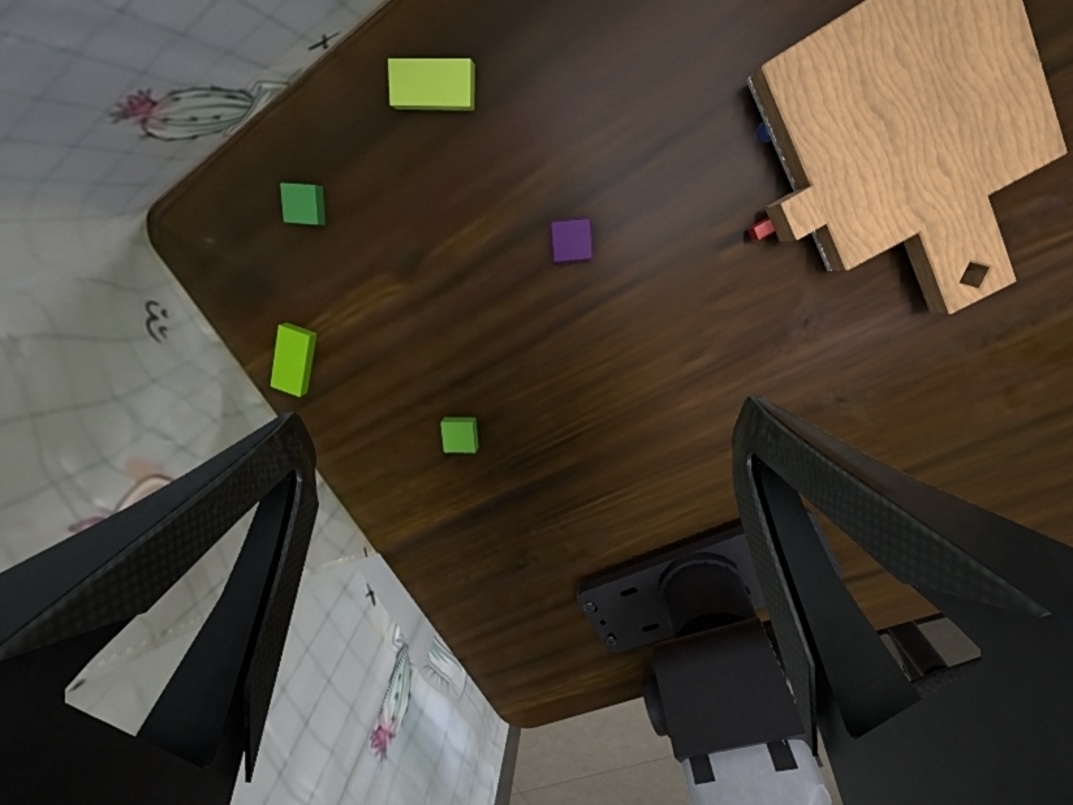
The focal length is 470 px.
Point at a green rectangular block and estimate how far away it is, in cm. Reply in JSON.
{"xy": [289, 358], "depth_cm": 38.4}
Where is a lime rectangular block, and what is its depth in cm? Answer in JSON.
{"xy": [431, 87], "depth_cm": 30.8}
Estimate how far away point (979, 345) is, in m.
0.318
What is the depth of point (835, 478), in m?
0.072
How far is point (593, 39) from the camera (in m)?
0.296
